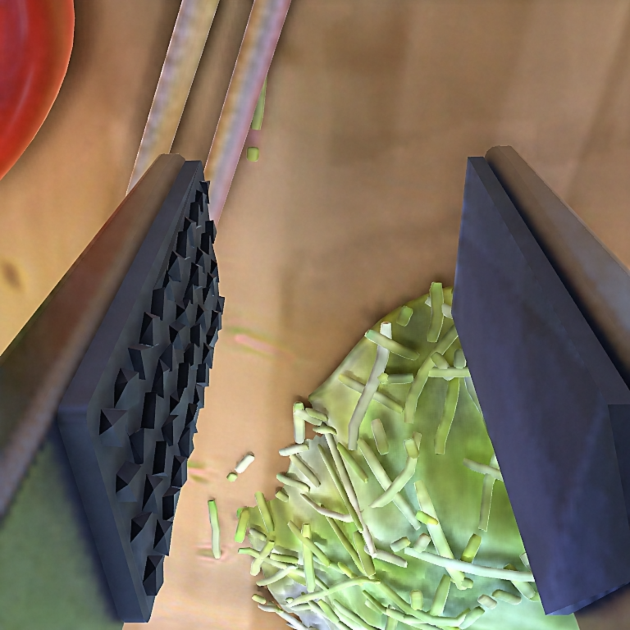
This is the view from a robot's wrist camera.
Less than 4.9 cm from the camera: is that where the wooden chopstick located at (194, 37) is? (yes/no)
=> No.
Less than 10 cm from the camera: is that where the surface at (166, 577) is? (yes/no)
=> No.
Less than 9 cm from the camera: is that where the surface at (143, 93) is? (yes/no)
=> No.
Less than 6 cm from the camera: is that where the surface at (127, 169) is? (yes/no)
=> No.
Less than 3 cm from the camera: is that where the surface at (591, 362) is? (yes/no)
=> No.
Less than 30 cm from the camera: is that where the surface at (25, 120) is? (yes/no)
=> Yes.
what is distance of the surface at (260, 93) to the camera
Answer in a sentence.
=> From the viewpoint of this photo, the surface at (260, 93) is 12.0 cm away.
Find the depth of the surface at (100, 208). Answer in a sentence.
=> From where the picture was taken, the surface at (100, 208) is about 13.7 cm away.
